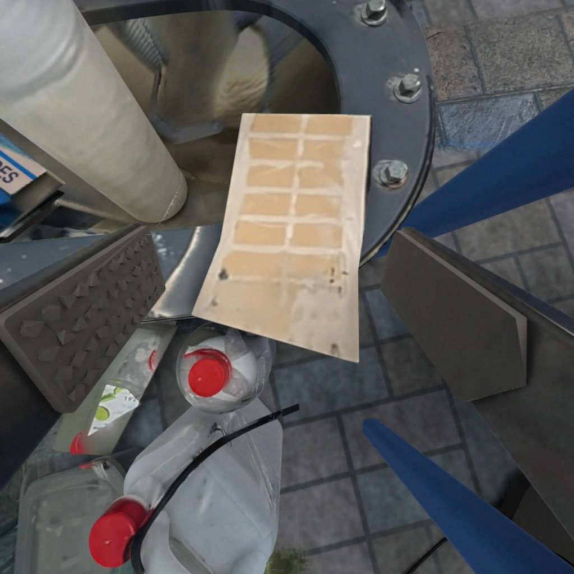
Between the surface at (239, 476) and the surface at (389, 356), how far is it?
37.3 centimeters.
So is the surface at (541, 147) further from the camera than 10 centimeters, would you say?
Yes.
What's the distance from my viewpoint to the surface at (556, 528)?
43.1 centimeters.
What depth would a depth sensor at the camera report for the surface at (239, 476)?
26.5 centimeters.
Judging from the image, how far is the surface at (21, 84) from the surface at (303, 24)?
15.4 centimeters.
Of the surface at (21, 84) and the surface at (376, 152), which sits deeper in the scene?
The surface at (376, 152).
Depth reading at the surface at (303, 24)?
15.0 centimeters.
